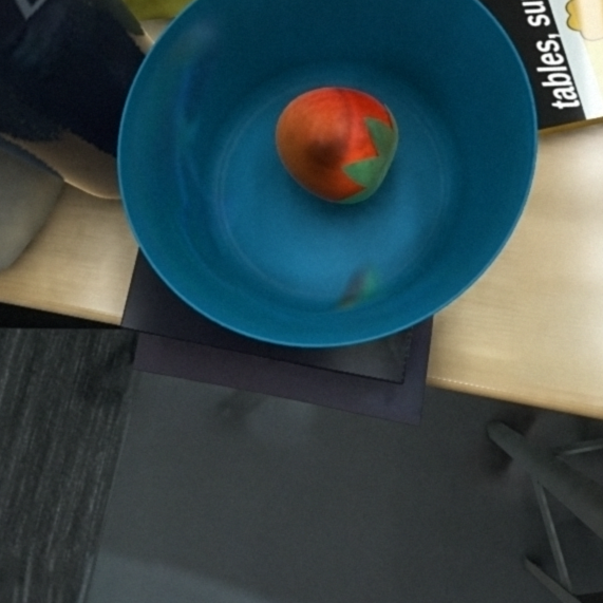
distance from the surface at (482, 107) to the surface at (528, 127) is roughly 2.6 centimetres
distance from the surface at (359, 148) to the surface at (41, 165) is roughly 16.2 centimetres
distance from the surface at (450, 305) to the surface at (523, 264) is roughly 4.4 centimetres
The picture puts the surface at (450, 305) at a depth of 23.6 centimetres.
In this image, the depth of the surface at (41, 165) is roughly 21.1 centimetres.
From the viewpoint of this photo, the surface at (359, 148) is 13.5 centimetres away.
